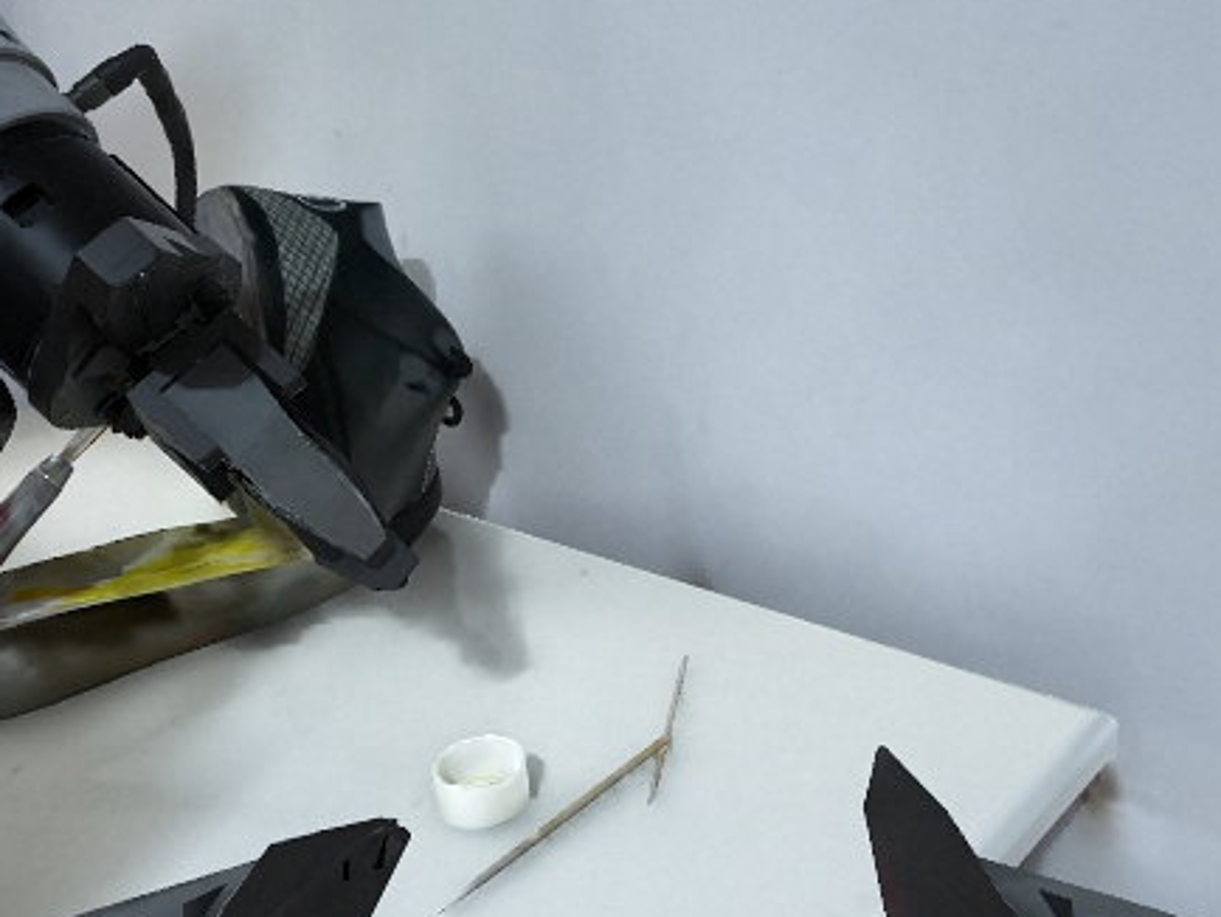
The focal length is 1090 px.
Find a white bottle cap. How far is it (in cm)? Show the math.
Pixel: (479, 789)
Endpoints: (436, 788), (528, 776)
Span in the image = sqrt((528 - 436)**2 + (788 - 776)**2) = 93 px
Real span ~ 3.0 cm
Distance = focal length * real span / span in the image = 1090 * 3.0 / 93 = 35.2 cm
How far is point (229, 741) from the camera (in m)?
0.428
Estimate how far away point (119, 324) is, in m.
0.295
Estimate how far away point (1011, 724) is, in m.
0.393
